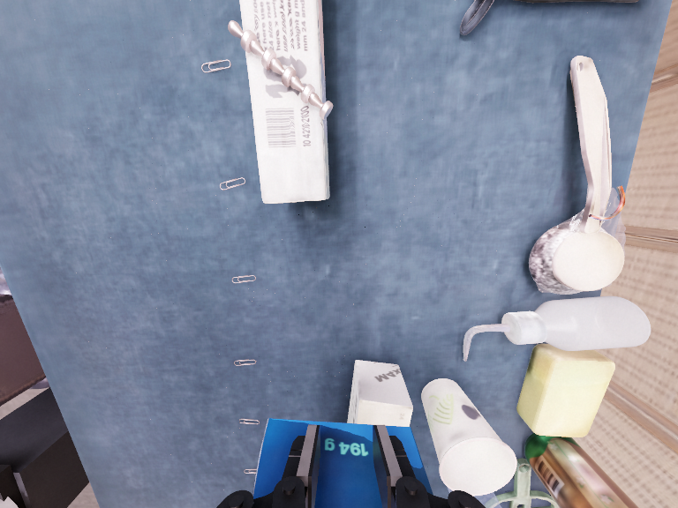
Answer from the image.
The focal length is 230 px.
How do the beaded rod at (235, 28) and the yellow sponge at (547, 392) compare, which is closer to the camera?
The beaded rod.
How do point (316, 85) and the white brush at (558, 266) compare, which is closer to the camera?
Point (316, 85).
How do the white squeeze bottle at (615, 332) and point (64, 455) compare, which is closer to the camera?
The white squeeze bottle at (615, 332).
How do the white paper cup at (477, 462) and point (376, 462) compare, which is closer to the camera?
Point (376, 462).
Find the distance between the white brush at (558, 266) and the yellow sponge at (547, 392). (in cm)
15.5 centimeters.
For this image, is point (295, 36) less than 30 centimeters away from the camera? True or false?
True.
